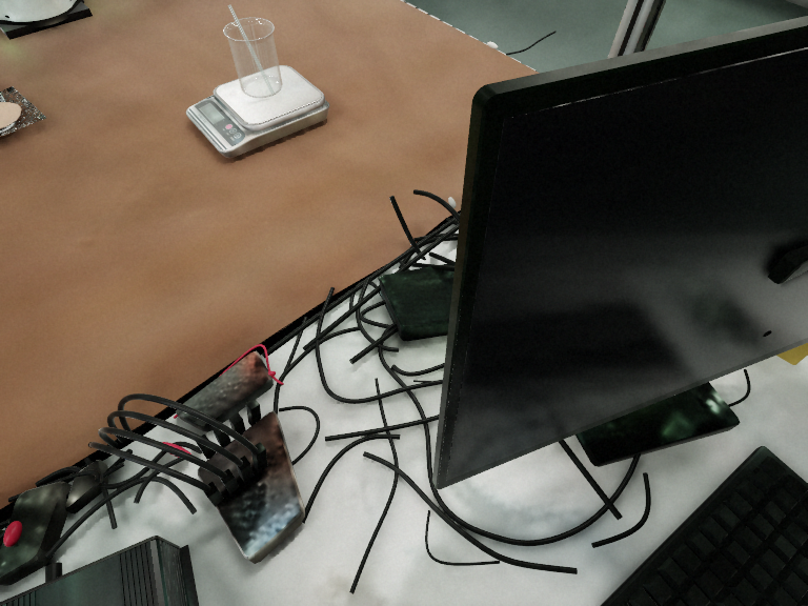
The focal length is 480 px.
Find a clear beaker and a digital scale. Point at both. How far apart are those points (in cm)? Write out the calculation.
Clear beaker: pixel (261, 75), depth ≈ 74.8 cm
Digital scale: pixel (247, 116), depth ≈ 75.2 cm
Offset across the image ≈ 6.7 cm
Depth offset = 75.2 - 74.8 = 0.4 cm
Distance = √(offset across the image² + depth offset²) = √(6.7² + 0.4²) = 6.7 cm
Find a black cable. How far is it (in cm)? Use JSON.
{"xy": [130, 436], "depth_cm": 40.7}
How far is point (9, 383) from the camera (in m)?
0.523
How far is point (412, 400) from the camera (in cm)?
52.3
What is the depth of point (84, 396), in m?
0.516
